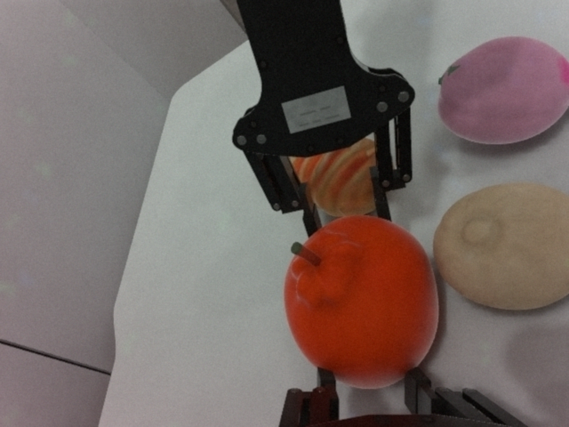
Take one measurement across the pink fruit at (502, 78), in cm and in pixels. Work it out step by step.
Actual size ~ 5.8 cm
Edge pixels: (502, 37), (502, 143)
Size in pixels = 143 - 37 = 106 px
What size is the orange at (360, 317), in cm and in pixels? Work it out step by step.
Actual size ~ 8.1 cm
Edge pixels: (360, 215), (360, 388)
Size in pixels = 388 - 215 = 173 px
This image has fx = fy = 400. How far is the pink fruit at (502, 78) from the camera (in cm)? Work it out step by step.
Depth = focal length * actual size / size in pixels = 400 * 5.8 / 106 = 21.9 cm
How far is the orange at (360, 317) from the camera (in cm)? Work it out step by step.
Depth = focal length * actual size / size in pixels = 400 * 8.1 / 173 = 18.7 cm
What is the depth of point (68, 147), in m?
0.431
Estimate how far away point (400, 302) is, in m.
0.172
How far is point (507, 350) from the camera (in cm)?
18.7
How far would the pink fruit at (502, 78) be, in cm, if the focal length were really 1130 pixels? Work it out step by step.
Depth = focal length * actual size / size in pixels = 1130 * 5.8 / 106 = 61.8 cm
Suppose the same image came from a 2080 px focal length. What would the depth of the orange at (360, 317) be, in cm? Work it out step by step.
Depth = focal length * actual size / size in pixels = 2080 * 8.1 / 173 = 97.4 cm
